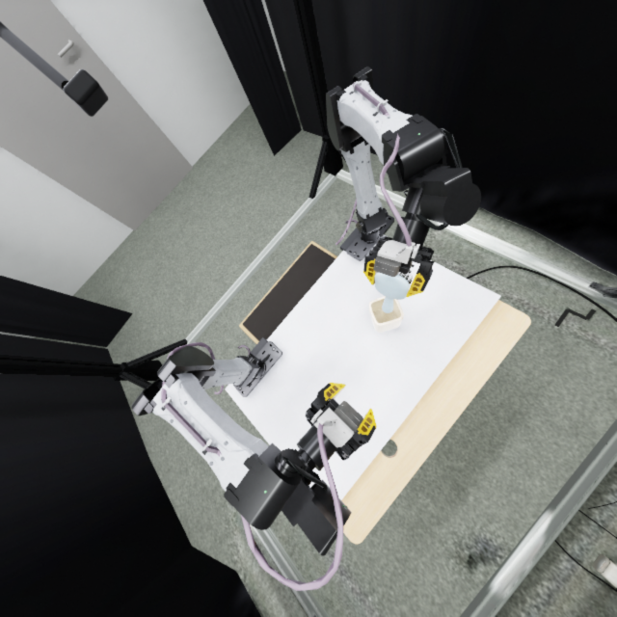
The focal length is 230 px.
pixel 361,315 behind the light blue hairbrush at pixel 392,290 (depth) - 0.300 m.
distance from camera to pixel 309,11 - 1.045 m.
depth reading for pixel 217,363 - 0.527 m.
